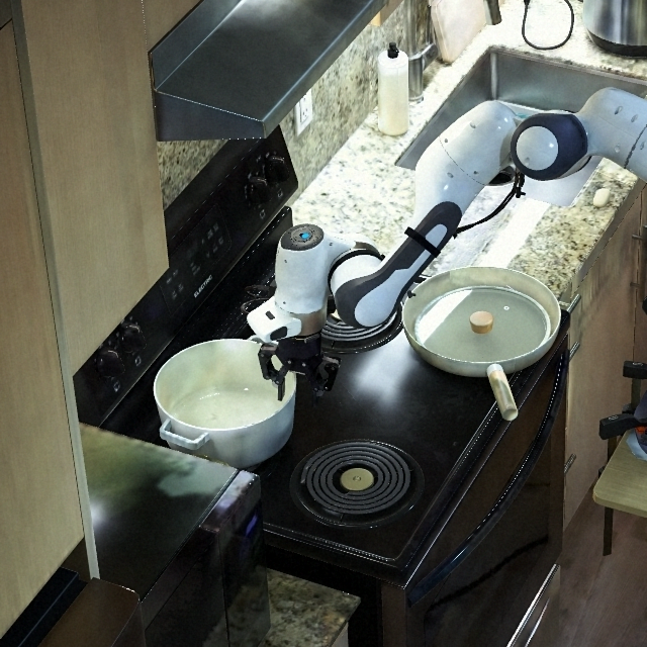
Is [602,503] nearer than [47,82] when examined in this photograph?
No

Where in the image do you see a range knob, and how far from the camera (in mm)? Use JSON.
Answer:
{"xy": [133, 337], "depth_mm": 3988}

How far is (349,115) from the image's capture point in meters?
4.937

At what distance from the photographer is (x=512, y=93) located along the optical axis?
5281mm

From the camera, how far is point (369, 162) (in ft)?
16.045

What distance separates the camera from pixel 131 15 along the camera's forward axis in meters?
3.336

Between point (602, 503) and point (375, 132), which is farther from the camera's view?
point (375, 132)

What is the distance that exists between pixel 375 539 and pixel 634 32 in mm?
1671

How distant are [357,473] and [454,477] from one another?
0.542ft

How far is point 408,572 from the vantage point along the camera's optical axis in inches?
151.54

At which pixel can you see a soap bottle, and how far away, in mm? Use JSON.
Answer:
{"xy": [399, 119], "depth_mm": 4937}

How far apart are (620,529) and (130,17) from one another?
7.473ft

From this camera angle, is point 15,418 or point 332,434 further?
point 332,434

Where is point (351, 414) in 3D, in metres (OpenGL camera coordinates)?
(0.049, -0.161, -4.160)

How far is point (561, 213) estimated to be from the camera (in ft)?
15.482

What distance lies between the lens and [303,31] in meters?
3.647

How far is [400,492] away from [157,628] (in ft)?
2.296

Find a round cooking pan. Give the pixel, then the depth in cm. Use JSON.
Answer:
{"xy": [416, 305], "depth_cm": 434.4}

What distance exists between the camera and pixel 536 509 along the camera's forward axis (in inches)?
175.84

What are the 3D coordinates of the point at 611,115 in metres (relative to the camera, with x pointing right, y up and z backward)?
(0.447, 0.323, -3.664)
